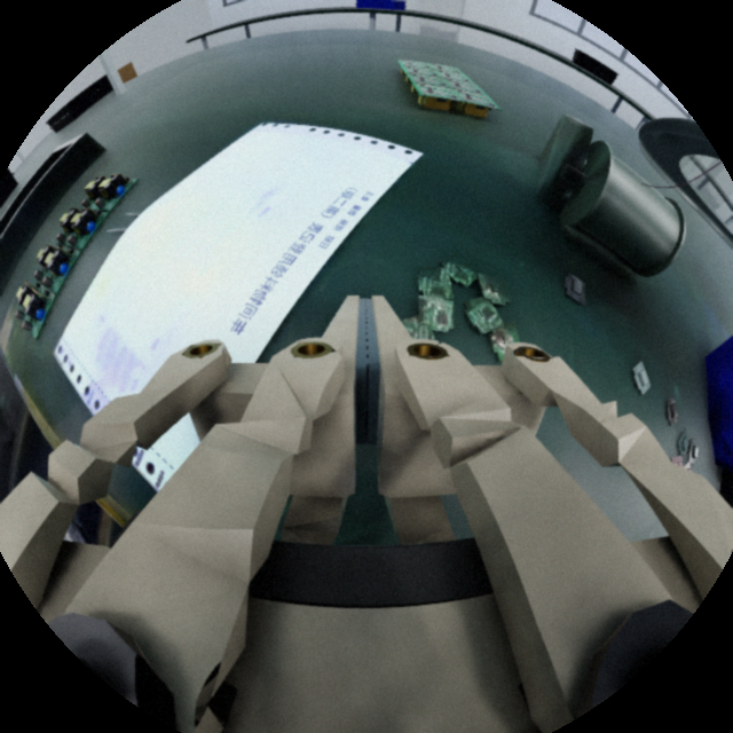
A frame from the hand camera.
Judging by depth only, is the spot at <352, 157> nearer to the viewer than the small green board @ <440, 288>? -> No.
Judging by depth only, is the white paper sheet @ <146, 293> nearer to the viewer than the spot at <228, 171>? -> Yes.
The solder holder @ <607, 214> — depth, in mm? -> 97mm.
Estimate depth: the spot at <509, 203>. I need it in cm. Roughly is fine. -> 14cm.
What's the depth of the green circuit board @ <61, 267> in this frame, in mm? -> 112mm.
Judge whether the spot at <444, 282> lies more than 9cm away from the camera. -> Yes.
